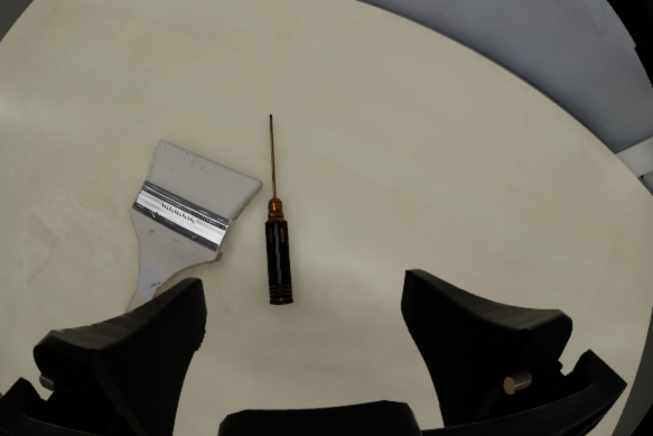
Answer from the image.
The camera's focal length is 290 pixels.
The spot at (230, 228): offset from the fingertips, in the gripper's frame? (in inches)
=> 2.2 inches to the left, 0.5 inches down, 4.5 inches forward
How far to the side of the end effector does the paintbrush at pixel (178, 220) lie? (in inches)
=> 3.9 inches to the left
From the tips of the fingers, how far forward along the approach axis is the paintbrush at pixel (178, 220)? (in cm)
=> 11.4 centimetres
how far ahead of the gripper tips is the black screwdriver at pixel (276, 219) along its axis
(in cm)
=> 11.6 centimetres
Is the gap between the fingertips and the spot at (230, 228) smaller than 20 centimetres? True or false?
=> true
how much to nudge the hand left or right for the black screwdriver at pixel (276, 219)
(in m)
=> 0.018 metres to the left
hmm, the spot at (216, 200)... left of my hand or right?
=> left
